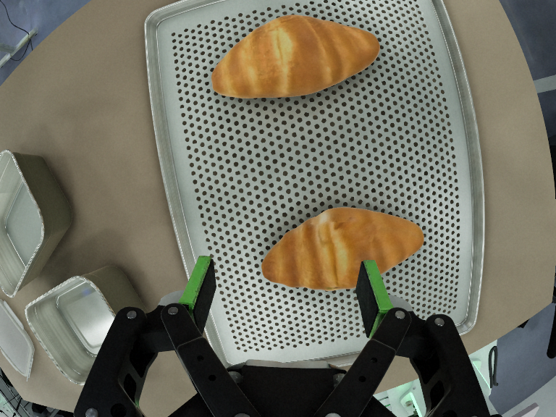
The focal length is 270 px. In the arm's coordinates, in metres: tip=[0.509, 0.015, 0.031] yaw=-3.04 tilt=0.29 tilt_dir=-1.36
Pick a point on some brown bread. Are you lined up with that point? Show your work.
Brown bread: at (334, 231)
Where the gripper would land: (289, 226)
Error right in the image: about 0.035 m
Error up in the image: about 0.007 m
Image right, in the arm's axes = (cos(yaw), sin(yaw)) = (cos(-3.04), sin(-3.04)) = (-0.995, -0.101)
Image up, in the arm's axes = (-sin(yaw), cos(yaw)) = (0.101, -0.995)
Move = error right * image right + error up * image up = 0.035 * (-0.995, -0.101) + 0.007 * (0.101, -0.995) = (-0.034, -0.011) m
New position = tip + move = (0.509, 0.015) + (-0.034, -0.011) = (0.475, 0.004) m
Length of the move = sqrt((-0.034)^2 + (-0.011)^2) = 0.036 m
Lined up (within 0.02 m)? 0.036 >= 0.02, so no
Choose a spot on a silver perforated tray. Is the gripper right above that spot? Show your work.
Silver perforated tray: at (179, 14)
Where the gripper would land: (289, 226)
Error right in the image: about -0.115 m
Error up in the image: about 0.214 m
Image right, in the arm's axes = (cos(yaw), sin(yaw)) = (cos(-3.04), sin(-3.04)) = (-0.995, -0.101)
Image up, in the arm's axes = (-sin(yaw), cos(yaw)) = (0.101, -0.995)
Move = error right * image right + error up * image up = -0.115 * (-0.995, -0.101) + 0.214 * (0.101, -0.995) = (0.136, -0.201) m
New position = tip + move = (0.509, 0.015) + (0.136, -0.201) = (0.645, -0.186) m
Length of the move = sqrt(0.136^2 + (-0.201)^2) = 0.243 m
Lined up (within 0.02 m)? 0.243 >= 0.02, so no
